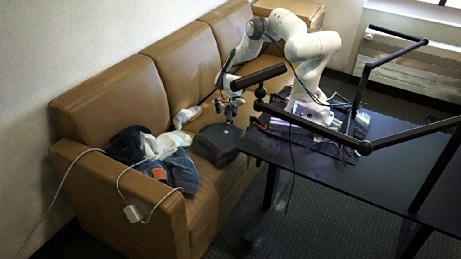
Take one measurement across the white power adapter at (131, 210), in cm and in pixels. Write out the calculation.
Physical size ≈ 8.4 cm
Edge pixels: (127, 204), (138, 221)
Size in the image = sqrt((138 - 127)^2 + (221 - 204)^2) = 20 px
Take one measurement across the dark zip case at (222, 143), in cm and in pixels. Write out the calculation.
Physical size ≈ 25.1 cm
Edge pixels: (202, 128), (238, 155)
Size in the image = sqrt((238 - 202)^2 + (155 - 128)^2) = 45 px
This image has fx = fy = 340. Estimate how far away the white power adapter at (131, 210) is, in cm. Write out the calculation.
Distance = focal length * physical size / size in the image = 340 * 8.4 / 20 = 142.8 cm
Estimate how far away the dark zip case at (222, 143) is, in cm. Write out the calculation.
Distance = focal length * physical size / size in the image = 340 * 25.1 / 45 = 189.6 cm
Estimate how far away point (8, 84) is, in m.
1.342
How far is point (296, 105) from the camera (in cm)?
150.3
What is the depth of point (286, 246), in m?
1.961
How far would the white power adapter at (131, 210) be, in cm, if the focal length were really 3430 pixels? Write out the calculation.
Distance = focal length * physical size / size in the image = 3430 * 8.4 / 20 = 1440.6 cm
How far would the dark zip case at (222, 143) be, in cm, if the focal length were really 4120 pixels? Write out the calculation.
Distance = focal length * physical size / size in the image = 4120 * 25.1 / 45 = 2298.0 cm
